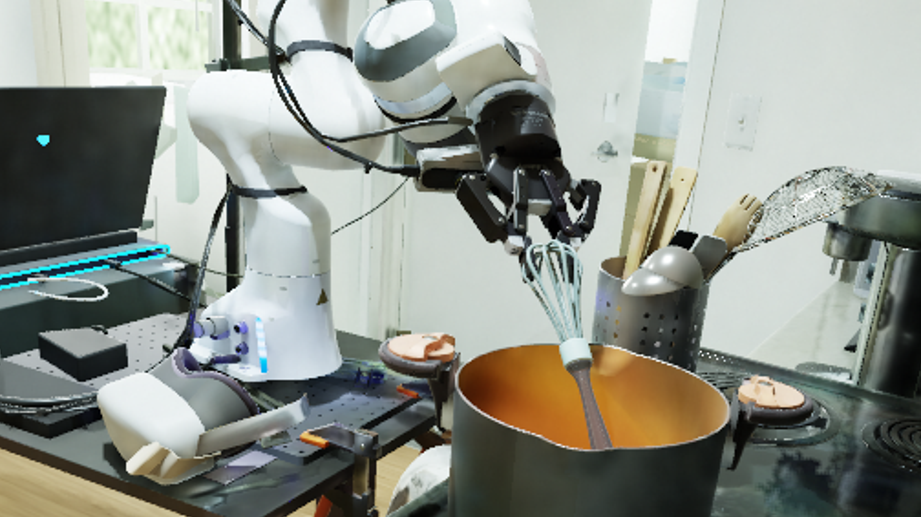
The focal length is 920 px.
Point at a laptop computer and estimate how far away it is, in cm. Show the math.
Position in the image: (52, 163)
Edge pixels: (39, 85), (39, 277)
Size in pixels = 277 - 85 = 192 px
Physical size: about 28.9 cm
Distance = focal length * physical size / size in pixels = 920 * 28.9 / 192 = 138.5 cm
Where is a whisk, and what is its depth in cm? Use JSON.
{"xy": [574, 357], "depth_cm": 75.8}
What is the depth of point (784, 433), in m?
1.16
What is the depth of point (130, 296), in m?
1.50
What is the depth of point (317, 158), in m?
1.15
